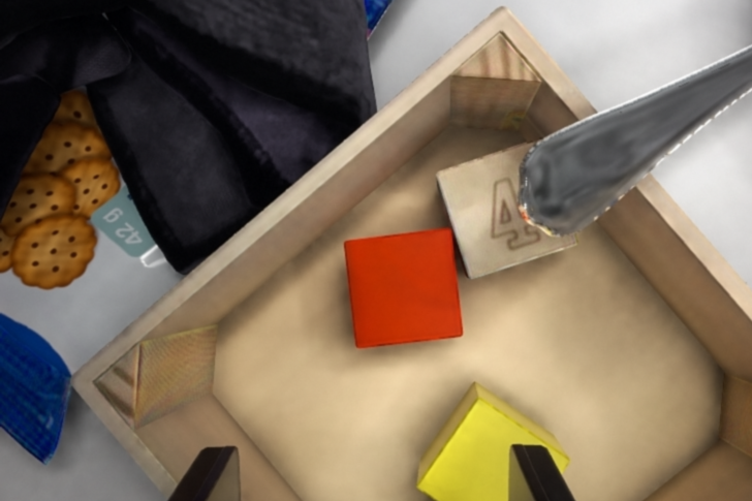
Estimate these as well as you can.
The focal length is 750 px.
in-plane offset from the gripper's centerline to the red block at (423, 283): right: 10 mm, up: 28 mm
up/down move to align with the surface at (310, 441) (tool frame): down: 24 mm
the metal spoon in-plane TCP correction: right: 51 mm, up: 64 mm
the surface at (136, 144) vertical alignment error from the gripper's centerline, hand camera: up: 65 mm
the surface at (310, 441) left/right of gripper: left
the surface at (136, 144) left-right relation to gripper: left
